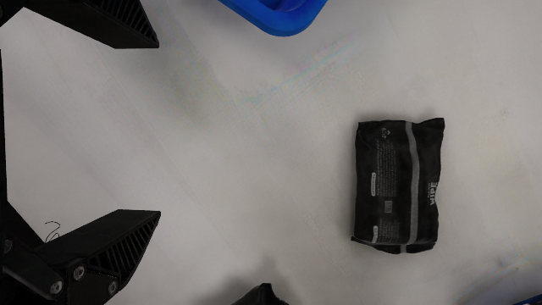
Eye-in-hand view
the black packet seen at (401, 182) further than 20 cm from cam yes
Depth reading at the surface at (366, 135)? 29.5 cm
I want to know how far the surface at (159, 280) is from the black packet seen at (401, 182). 25.6 cm
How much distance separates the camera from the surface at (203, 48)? 27.5 cm
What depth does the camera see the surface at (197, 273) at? 30.7 cm
